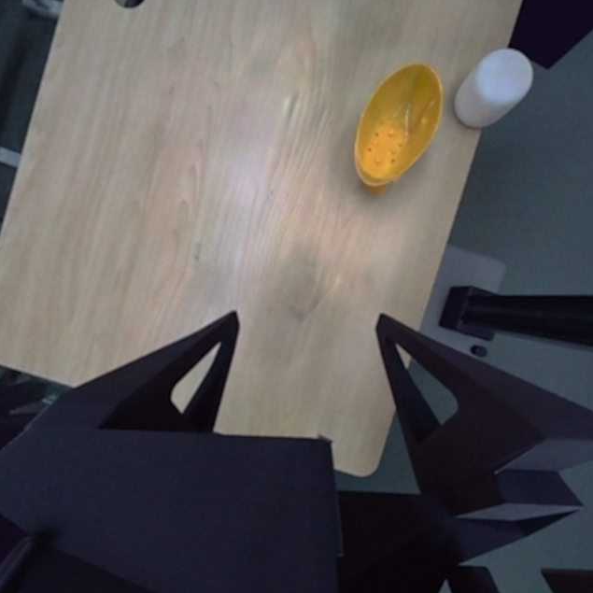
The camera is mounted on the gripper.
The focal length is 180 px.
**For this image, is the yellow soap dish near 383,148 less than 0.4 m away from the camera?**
yes

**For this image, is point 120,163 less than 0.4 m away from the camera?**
yes

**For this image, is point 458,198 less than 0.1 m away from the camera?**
no

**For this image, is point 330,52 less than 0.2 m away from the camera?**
no

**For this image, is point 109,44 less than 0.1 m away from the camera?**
no

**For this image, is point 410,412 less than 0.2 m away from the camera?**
yes

